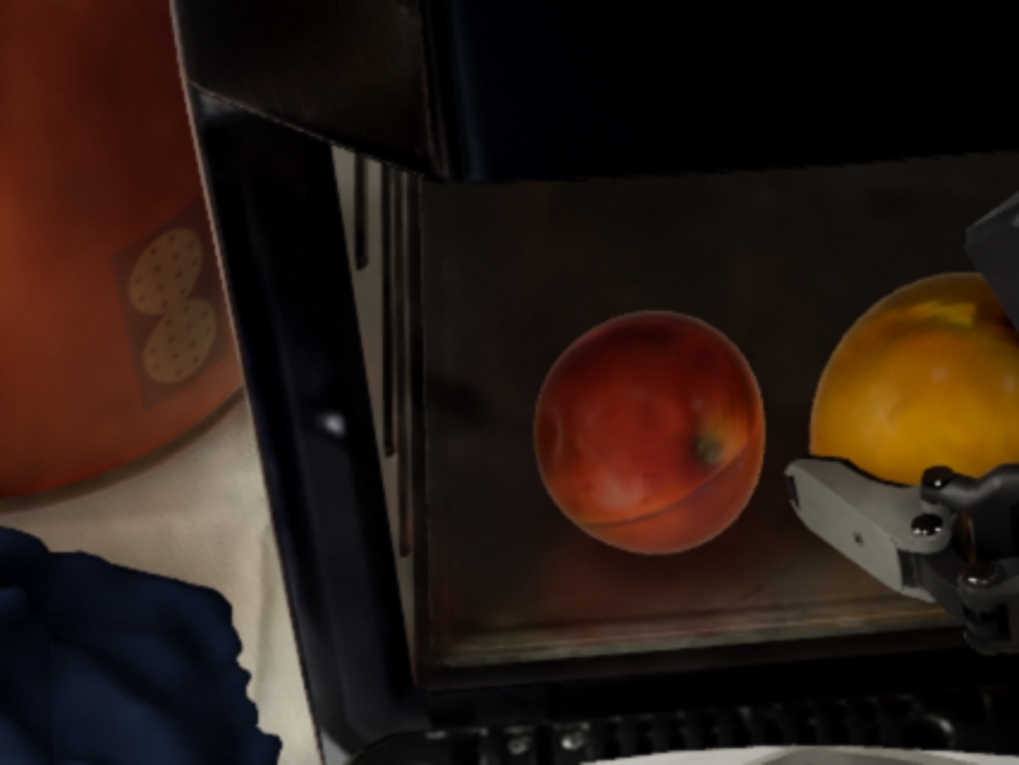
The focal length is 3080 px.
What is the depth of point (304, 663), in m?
0.798
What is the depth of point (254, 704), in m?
0.877
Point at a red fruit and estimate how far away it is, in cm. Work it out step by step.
Pixel: (673, 417)
Endpoints: (649, 310), (649, 554)
Apparent span = 554 - 310 = 244 px
True span ≈ 6.4 cm
Distance from the camera = focal length · true span / apparent span = 3080 · 6.4 / 244 = 80.8 cm
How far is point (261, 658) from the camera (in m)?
0.889
